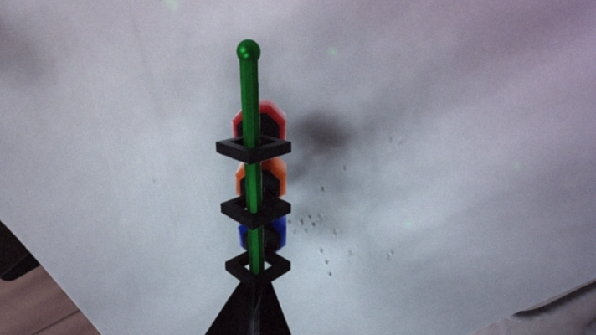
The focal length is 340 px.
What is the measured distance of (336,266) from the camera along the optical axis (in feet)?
0.509

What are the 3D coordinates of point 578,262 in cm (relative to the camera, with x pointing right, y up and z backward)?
(12.8, -4.3, -15.8)

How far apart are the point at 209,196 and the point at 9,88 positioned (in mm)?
82

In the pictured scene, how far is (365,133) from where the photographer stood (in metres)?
0.134

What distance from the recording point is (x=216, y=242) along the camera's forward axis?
14.9 cm

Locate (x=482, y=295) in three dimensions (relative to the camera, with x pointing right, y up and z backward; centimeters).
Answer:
(8.7, -6.0, -16.3)

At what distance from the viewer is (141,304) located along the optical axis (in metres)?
0.160

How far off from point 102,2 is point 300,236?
115 mm

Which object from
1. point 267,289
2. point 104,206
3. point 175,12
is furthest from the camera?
point 104,206

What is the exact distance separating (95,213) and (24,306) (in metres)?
1.392

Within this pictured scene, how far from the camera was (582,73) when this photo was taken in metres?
0.128

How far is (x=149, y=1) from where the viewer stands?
116 mm

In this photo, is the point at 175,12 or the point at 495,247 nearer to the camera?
the point at 175,12

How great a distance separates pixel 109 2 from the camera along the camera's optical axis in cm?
11.6

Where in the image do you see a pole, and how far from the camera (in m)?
(246, 47), 0.073 m

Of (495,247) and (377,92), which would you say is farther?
(495,247)

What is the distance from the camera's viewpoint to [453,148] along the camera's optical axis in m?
0.137

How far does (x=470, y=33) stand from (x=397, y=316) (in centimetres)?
12.8
